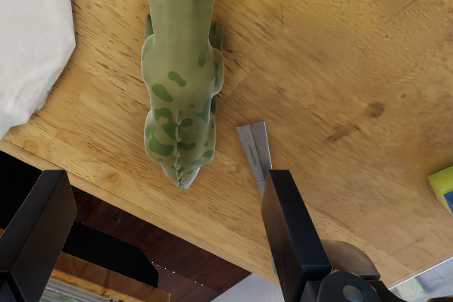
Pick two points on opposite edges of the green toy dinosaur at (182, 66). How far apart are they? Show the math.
Real size ≈ 4.1 cm
Edges: (141, 66), (224, 66)
Size in pixels = 224 - 141 = 83 px
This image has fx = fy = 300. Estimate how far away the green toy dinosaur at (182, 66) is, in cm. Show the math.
Depth = focal length · real size / size in pixels = 300 · 4.1 / 83 = 14.8 cm
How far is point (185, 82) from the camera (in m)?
0.139
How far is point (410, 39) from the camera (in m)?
0.180
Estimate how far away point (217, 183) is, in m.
0.246
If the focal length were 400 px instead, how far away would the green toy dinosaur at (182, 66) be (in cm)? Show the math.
Depth = focal length · real size / size in pixels = 400 · 4.1 / 83 = 19.8 cm
